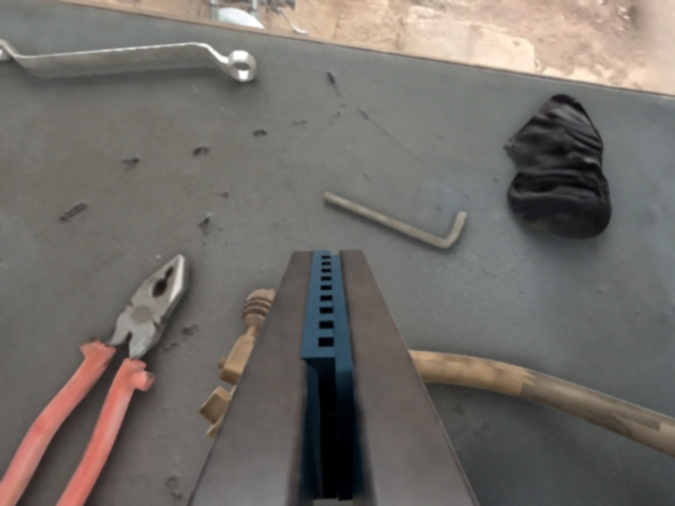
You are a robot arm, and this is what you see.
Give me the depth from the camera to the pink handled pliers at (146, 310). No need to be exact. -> 9 inches.
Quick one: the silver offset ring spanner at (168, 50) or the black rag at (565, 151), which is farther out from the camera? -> The silver offset ring spanner.
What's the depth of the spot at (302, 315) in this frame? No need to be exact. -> 2 inches.
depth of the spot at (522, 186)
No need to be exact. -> 10 inches.
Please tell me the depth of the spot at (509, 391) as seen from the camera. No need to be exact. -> 8 inches.
